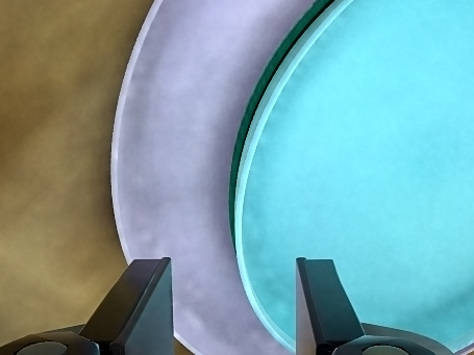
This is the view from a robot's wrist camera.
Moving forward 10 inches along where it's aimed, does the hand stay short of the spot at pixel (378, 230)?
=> no
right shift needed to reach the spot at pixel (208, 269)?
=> no
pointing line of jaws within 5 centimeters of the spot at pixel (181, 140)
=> yes
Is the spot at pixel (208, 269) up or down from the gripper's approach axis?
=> down
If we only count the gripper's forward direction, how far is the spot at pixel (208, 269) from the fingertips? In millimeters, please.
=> 120 millimeters
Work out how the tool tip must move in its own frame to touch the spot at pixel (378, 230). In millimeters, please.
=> right by 53 millimeters, down by 14 millimeters, forward by 127 millimeters
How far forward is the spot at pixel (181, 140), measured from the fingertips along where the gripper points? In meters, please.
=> 0.098 meters
